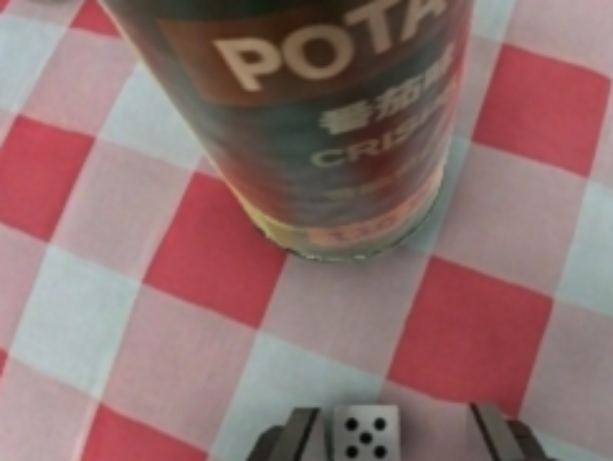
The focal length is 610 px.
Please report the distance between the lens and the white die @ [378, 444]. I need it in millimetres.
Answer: 152 mm
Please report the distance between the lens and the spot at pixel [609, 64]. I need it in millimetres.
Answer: 191 mm
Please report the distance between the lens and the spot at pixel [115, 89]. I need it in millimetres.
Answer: 213 mm
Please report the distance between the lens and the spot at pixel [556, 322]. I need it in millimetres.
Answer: 171 mm
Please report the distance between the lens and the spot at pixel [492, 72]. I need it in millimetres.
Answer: 197 mm
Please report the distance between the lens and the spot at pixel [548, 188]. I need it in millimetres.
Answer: 181 mm
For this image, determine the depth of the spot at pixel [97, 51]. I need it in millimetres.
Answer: 220 mm
